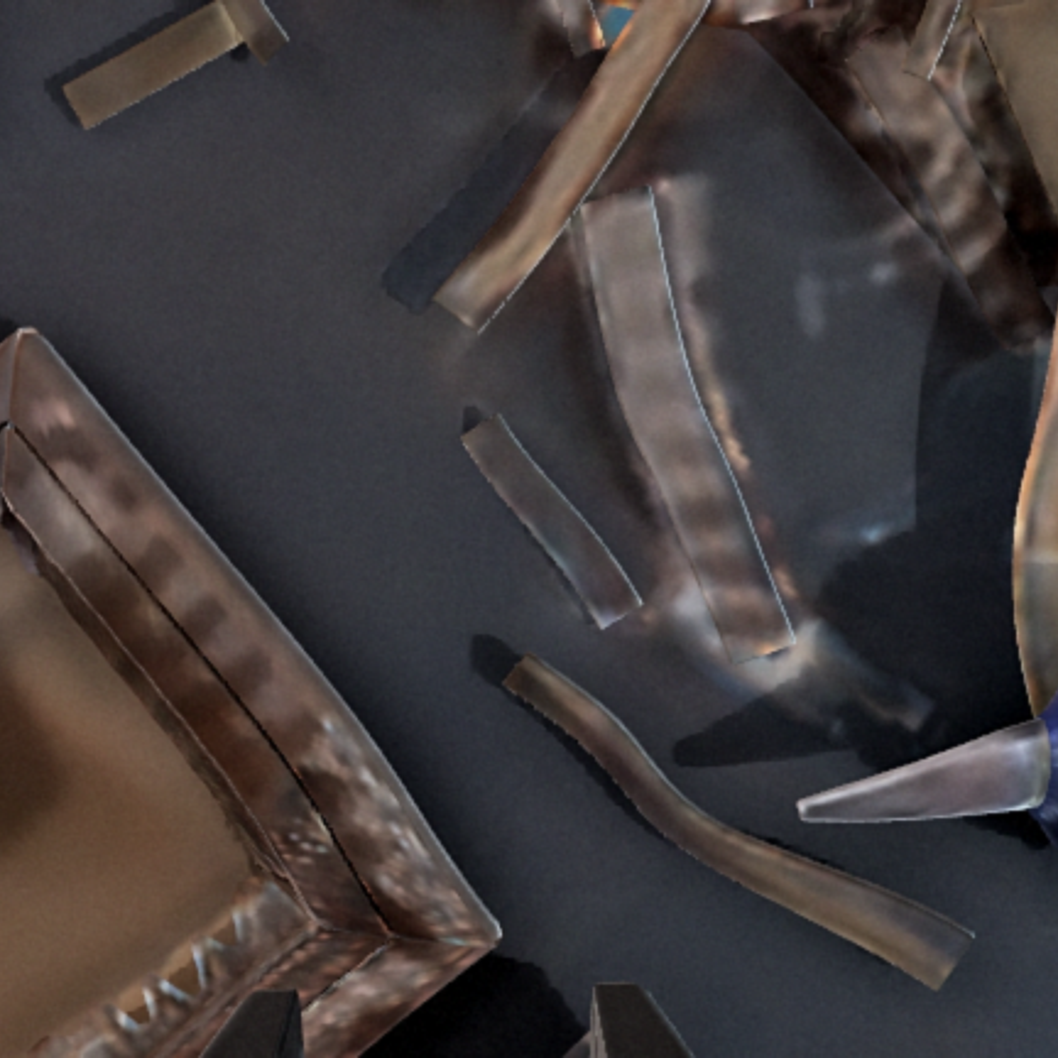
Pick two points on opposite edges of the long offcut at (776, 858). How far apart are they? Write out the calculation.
Actual size ≈ 4.7 cm
Opposite edges: (506, 687), (952, 969)
Size in pixels = √((952 - 506)² + (969 - 687)²) = 528 px
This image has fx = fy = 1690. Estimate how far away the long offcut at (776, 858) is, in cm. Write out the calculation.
Distance from the camera = focal length × actual size / size in pixels = 1690 × 4.7 / 528 = 15.0 cm
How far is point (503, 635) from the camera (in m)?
0.156
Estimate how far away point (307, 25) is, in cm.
15.8
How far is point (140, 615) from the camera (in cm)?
14.4
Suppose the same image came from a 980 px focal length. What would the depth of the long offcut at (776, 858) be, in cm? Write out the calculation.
Distance from the camera = focal length × actual size / size in pixels = 980 × 4.7 / 528 = 8.7 cm
